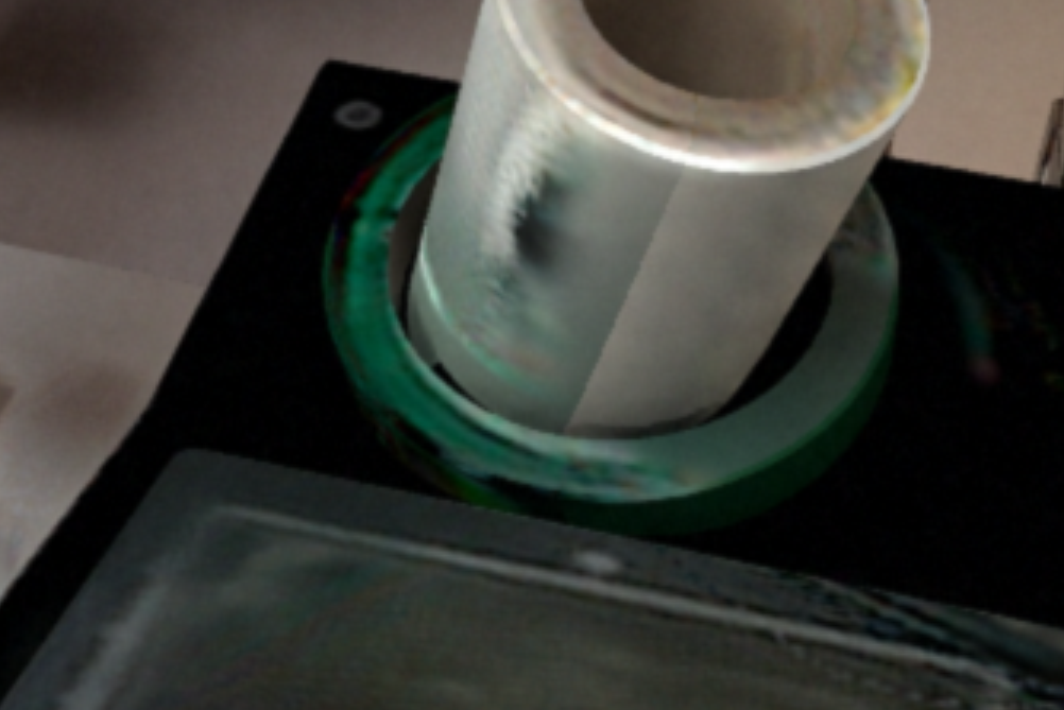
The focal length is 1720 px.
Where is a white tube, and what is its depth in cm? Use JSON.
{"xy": [664, 157], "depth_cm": 21.1}
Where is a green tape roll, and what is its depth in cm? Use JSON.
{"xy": [371, 253], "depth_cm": 28.3}
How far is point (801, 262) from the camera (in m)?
0.241
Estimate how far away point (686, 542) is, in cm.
25.9
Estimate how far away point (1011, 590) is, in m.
0.256
